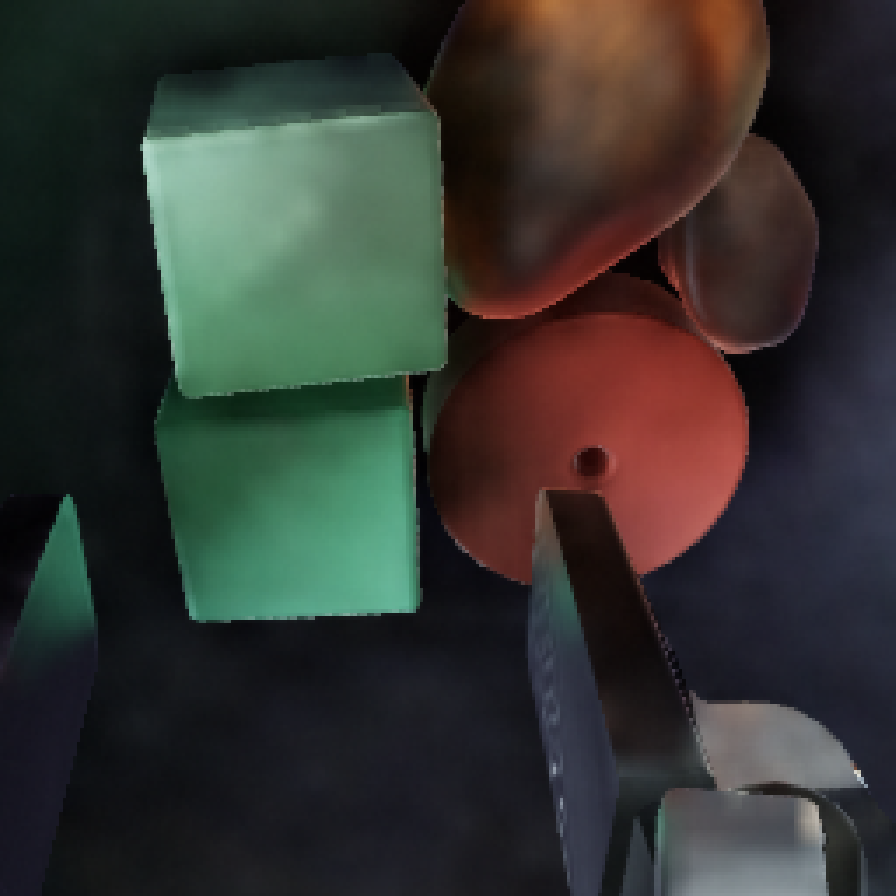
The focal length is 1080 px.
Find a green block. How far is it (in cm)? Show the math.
Position in the image: (323, 201)
Opposite edges: (157, 238), (443, 206)
Apparent span = √((443 - 157)² + (238 - 206)²) = 288 px
Actual span ≈ 2.5 cm
Depth = focal length × actual span / apparent span = 1080 × 2.5 / 288 = 9.4 cm
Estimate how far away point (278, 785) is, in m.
0.144
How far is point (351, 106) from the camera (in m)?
0.092
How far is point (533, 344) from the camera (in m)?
0.113
